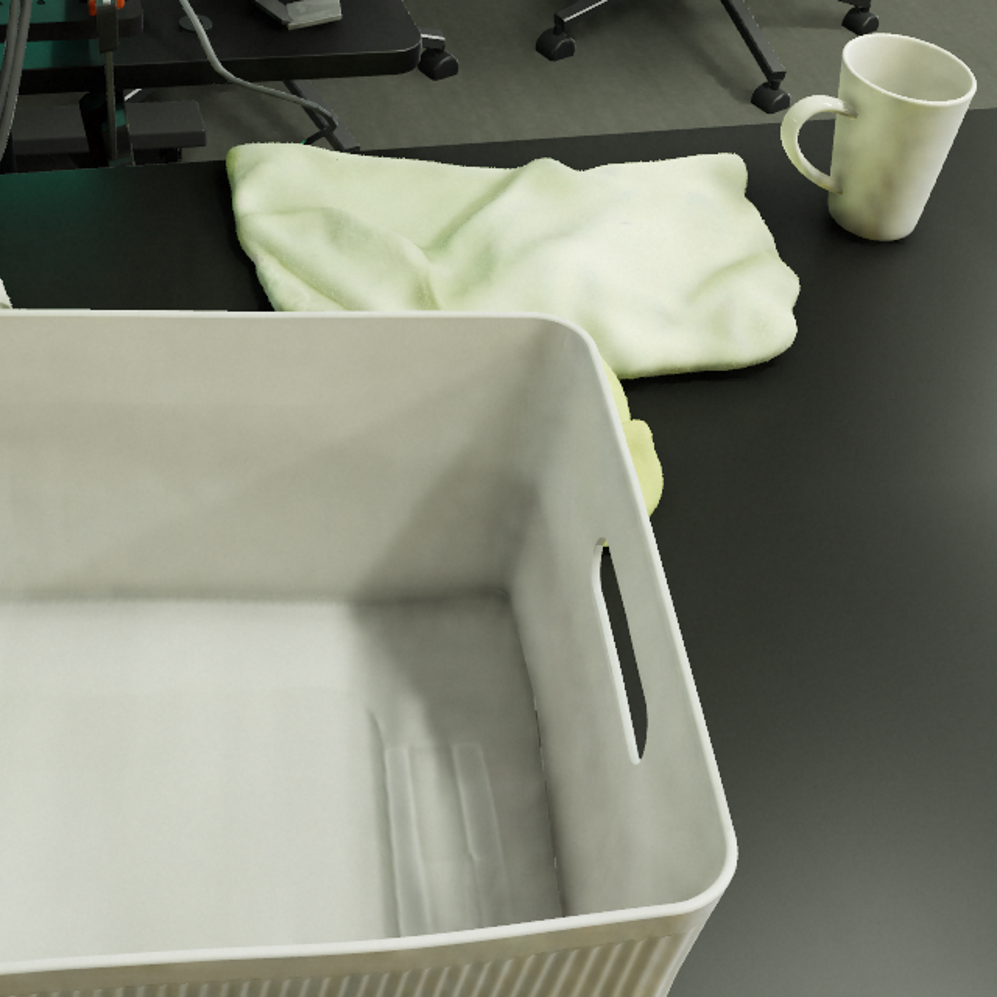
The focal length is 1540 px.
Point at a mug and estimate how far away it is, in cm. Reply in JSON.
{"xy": [913, 81], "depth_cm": 101.4}
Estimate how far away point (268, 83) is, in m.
2.413
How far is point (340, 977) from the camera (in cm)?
45.1
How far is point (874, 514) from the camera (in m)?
0.846
